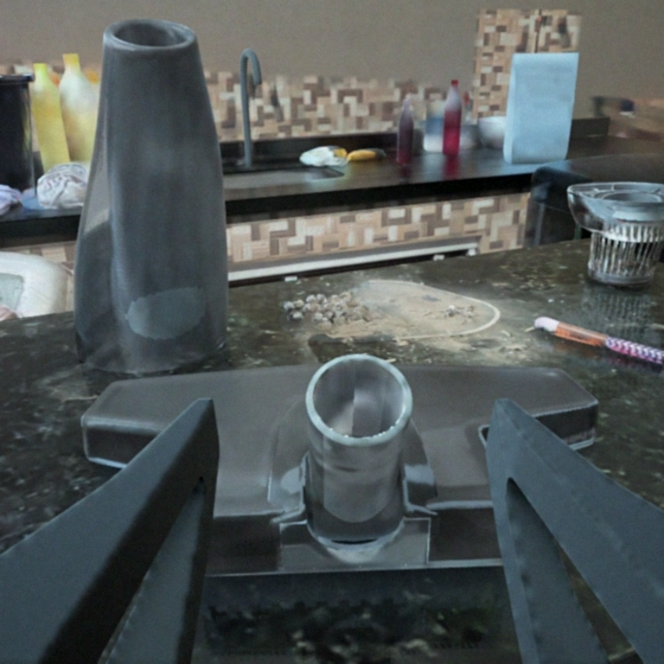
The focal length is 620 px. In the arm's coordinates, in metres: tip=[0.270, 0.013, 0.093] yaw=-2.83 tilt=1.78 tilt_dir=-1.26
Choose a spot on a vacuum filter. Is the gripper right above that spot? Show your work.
Vacuum filter: at (637, 205)
Going straight down, the gripper lands: below the picture
Offset right in the picture ~ 0.215 m
Offset up in the picture ~ 0.342 m
Picture right, in the arm's axes = (cos(yaw), sin(yaw)) = (cos(-2.83), sin(-2.83)) = (-0.952, -0.307)
Picture up, in the arm's axes = (-sin(yaw), cos(yaw)) = (0.307, -0.952)
Move = offset right * picture right + offset up * picture up = 0.215 * (-0.952, -0.307) + 0.342 * (0.307, -0.952) = (-0.100, -0.392) m
Target = tip + move = (0.270, 0.013) + (-0.100, -0.392) = (0.170, -0.379) m
Distance to move = sqrt((-0.100)**2 + (-0.392)**2) = 0.405 m
Lined up (within 0.02 m)? 0.405 >= 0.02, so no
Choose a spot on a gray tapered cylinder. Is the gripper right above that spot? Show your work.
Gray tapered cylinder: at (147, 258)
Going straight down, the gripper lands: below the picture
Offset right in the picture ~ -0.106 m
Offset up in the picture ~ 0.223 m
Picture right, in the arm's axes = (cos(yaw), sin(yaw)) = (cos(-2.83), sin(-2.83)) = (-0.952, -0.307)
Picture up, in the arm's axes = (-sin(yaw), cos(yaw)) = (0.307, -0.952)
Move = offset right * picture right + offset up * picture up = -0.106 * (-0.952, -0.307) + 0.223 * (0.307, -0.952) = (0.169, -0.180) m
Target = tip + move = (0.270, 0.013) + (0.169, -0.180) = (0.439, -0.167) m
Distance to move = sqrt(0.169**2 + (-0.180)**2) = 0.247 m
Lined up (within 0.02 m)? 0.247 >= 0.02, so no
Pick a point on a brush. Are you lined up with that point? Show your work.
Brush: at (548, 328)
Going straight down, the gripper lands: below the picture
Offset right in the picture ~ 0.134 m
Offset up in the picture ~ 0.263 m
Picture right, in the arm's axes = (cos(yaw), sin(yaw)) = (cos(-2.83), sin(-2.83)) = (-0.952, -0.307)
Picture up, in the arm's axes = (-sin(yaw), cos(yaw)) = (0.307, -0.952)
Move = offset right * picture right + offset up * picture up = 0.134 * (-0.952, -0.307) + 0.263 * (0.307, -0.952) = (-0.047, -0.292) m
Target = tip + move = (0.270, 0.013) + (-0.047, -0.292) = (0.223, -0.279) m
Distance to move = sqrt((-0.047)**2 + (-0.292)**2) = 0.296 m
Lined up (within 0.02 m)? 0.296 >= 0.02, so no
